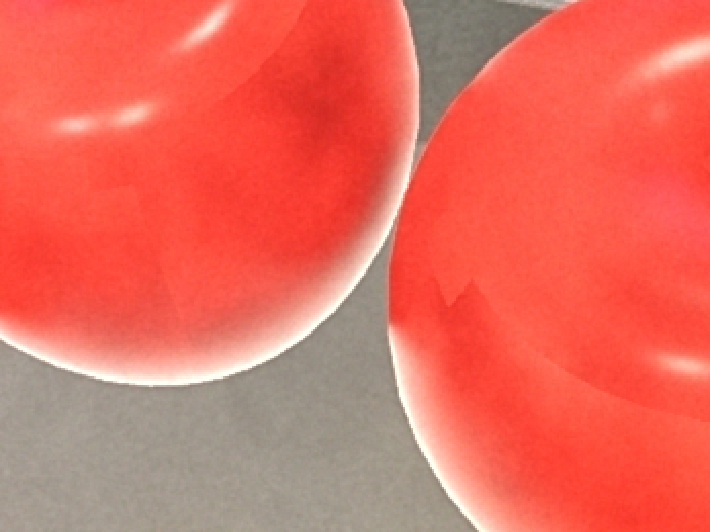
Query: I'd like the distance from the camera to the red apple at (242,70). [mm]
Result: 163
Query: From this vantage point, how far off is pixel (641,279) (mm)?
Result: 138
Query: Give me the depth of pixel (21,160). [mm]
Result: 162
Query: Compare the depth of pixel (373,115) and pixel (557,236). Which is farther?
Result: pixel (373,115)
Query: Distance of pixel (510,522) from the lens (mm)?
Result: 152
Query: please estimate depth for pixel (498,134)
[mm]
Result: 150
